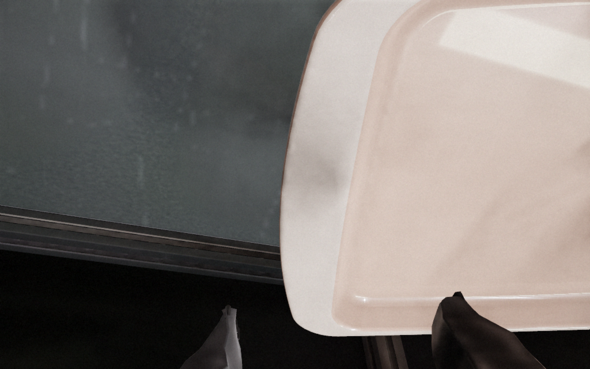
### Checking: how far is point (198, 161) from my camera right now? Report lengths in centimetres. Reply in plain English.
About 29.1 centimetres.

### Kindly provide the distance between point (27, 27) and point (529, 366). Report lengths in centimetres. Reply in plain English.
I get 24.3 centimetres.

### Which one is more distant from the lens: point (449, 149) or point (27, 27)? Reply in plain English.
Point (27, 27) is the farther one.

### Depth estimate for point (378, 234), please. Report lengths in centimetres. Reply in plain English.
Maybe 17.1 centimetres.

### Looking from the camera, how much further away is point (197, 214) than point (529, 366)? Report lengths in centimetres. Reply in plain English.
It's 23.2 centimetres farther away.

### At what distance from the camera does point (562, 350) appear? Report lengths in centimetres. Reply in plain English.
About 39.9 centimetres.

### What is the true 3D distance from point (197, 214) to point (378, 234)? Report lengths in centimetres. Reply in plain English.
Close to 17.9 centimetres.

